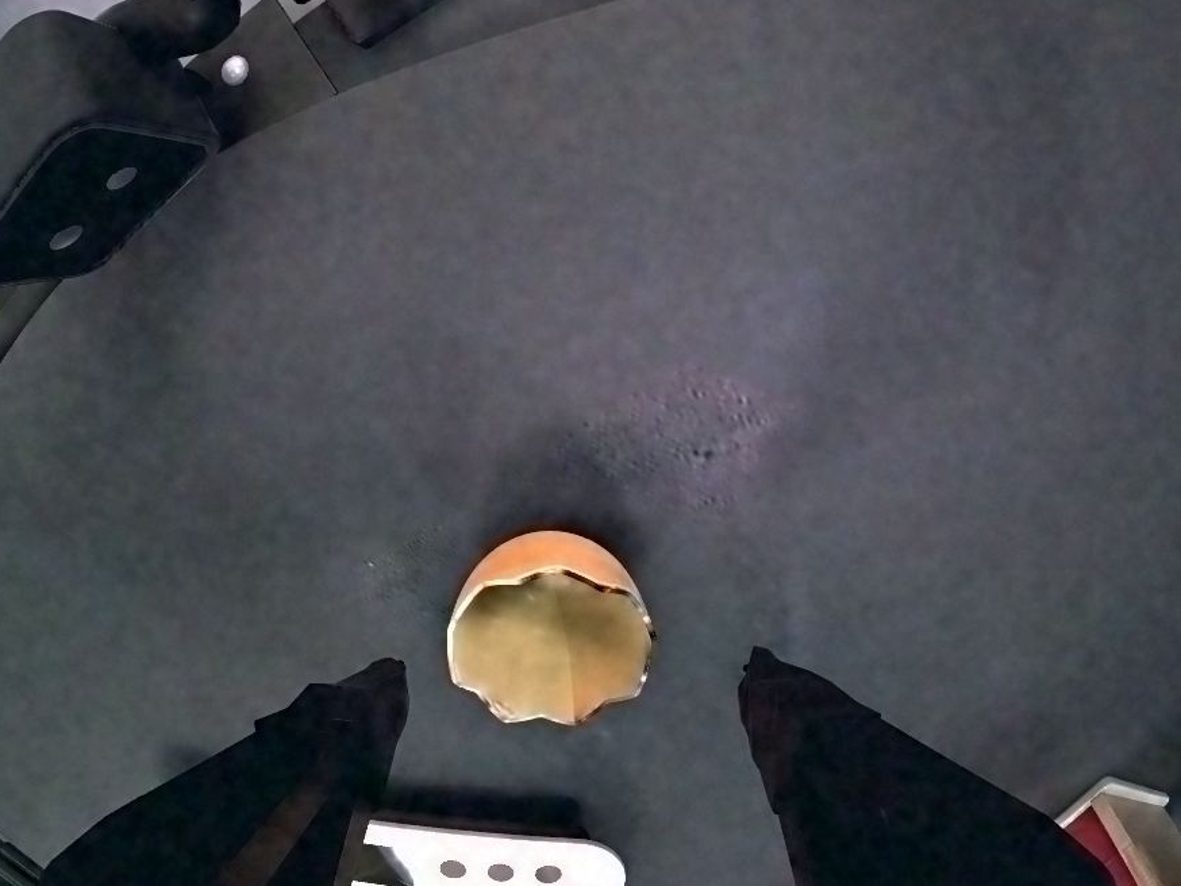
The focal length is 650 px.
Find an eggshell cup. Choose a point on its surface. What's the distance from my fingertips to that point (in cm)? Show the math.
Where the fingertips would meet: at (574, 670), depth ≈ 11.7 cm
Eggshell cup: at (569, 601), depth ≈ 15.4 cm
Ahead = object depth − fingertip depth = 15.4 − 11.7 = 3.7 cm
Right of the fingertips ≈ -0.1 cm
Down from the fingertips ≈ -0.4 cm
Straight-line distance = √(ahead² + right² + down²) = √(3.7² + (-0.1)² + (-0.4)²) = 3.7 cm
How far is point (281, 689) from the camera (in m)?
0.17
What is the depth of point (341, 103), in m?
0.11
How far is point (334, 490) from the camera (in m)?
0.14
